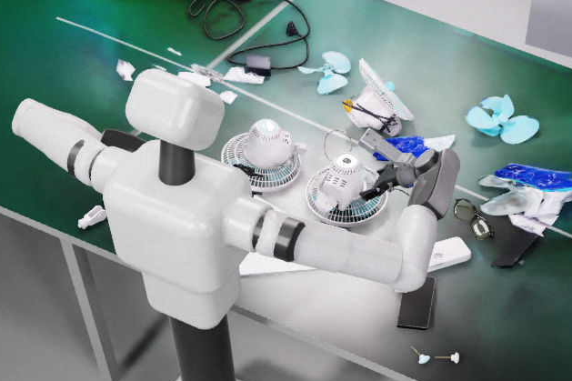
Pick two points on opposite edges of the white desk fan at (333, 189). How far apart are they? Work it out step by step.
True span ≈ 18.1 cm
Edges: (308, 208), (364, 166)
Span in the image = sqrt((364 - 308)^2 + (208 - 166)^2) = 70 px
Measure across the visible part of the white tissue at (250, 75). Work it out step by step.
True span ≈ 11.3 cm
Edges: (226, 74), (264, 76)
Span in the image = sqrt((264 - 226)^2 + (76 - 74)^2) = 38 px
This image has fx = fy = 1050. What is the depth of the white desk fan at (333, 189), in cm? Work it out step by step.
Distance = focal length * true span / span in the image = 1050 * 18.1 / 70 = 271.5 cm
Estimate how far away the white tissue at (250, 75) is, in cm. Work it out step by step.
Distance = focal length * true span / span in the image = 1050 * 11.3 / 38 = 312.2 cm
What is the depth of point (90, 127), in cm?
240.2
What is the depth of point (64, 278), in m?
3.560
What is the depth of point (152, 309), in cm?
345.9
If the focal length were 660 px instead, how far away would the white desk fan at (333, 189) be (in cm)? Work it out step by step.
Distance = focal length * true span / span in the image = 660 * 18.1 / 70 = 170.7 cm
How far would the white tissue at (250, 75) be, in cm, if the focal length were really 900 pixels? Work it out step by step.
Distance = focal length * true span / span in the image = 900 * 11.3 / 38 = 267.6 cm
